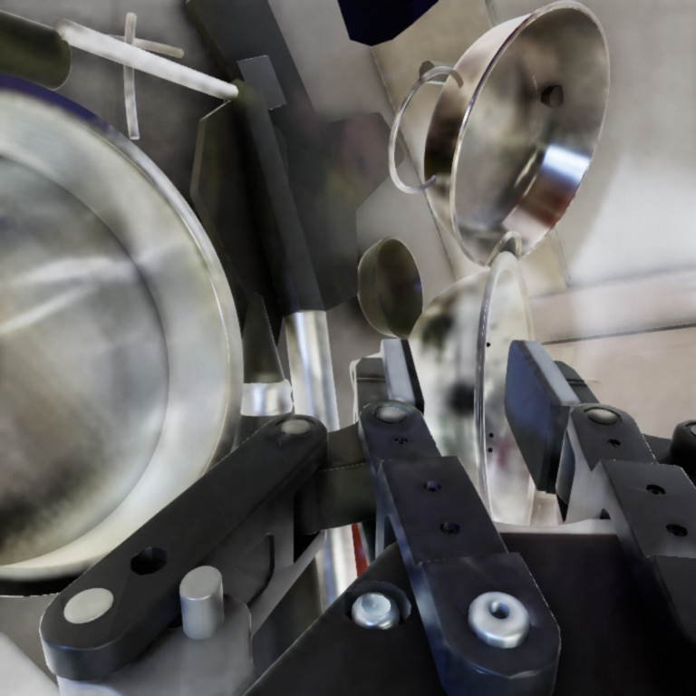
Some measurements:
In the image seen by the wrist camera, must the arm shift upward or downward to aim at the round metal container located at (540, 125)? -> up
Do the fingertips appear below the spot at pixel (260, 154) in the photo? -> yes
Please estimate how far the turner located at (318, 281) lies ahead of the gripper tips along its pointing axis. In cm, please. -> 5.5
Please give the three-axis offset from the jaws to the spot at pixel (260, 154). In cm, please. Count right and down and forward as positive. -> [-5.2, -5.2, +4.1]
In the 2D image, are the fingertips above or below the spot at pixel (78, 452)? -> above
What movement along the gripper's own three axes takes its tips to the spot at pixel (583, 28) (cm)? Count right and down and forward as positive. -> [+5.0, -8.7, +7.7]
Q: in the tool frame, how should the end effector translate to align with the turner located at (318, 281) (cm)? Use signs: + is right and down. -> [-3.6, -1.0]
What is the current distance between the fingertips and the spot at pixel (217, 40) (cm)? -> 12.2
